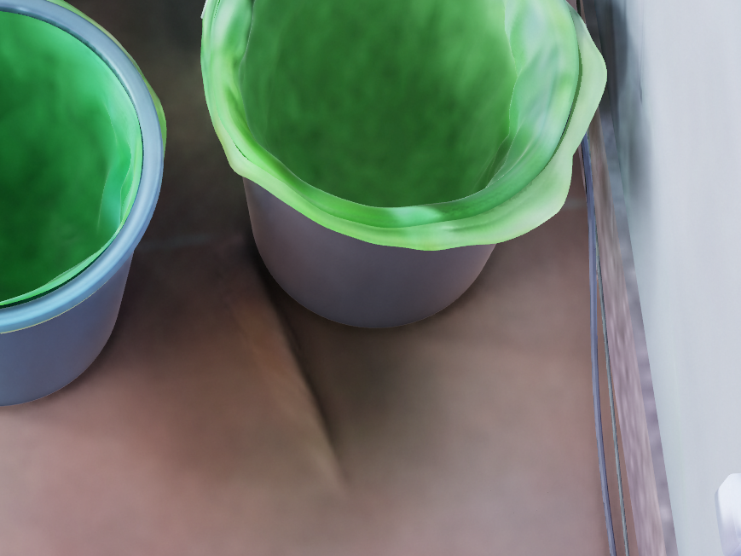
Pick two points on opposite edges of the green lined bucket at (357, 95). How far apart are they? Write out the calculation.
Real span ~ 28.2 cm
Edge pixels: (225, 154), (584, 24)
Span in pixels = sqrt((584 - 225)**2 + (154 - 24)**2) = 382 px
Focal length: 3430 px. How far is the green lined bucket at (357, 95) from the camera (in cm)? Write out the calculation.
Distance = focal length * real span / span in pixels = 3430 * 28.2 / 382 = 253.2 cm
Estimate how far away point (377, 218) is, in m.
2.448
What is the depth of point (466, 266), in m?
2.637
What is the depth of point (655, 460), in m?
2.594
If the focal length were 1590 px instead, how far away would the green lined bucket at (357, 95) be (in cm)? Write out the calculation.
Distance = focal length * real span / span in pixels = 1590 * 28.2 / 382 = 117.4 cm
